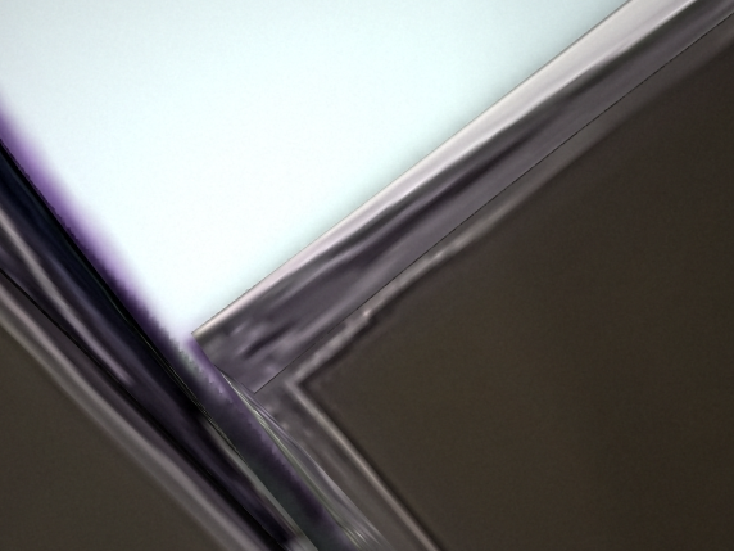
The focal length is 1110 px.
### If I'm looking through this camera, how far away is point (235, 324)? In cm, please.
~18.5 cm

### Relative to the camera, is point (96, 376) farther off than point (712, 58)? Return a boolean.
true

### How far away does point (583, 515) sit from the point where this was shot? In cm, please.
~17.1 cm

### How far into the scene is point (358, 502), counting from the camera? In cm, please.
~18.4 cm

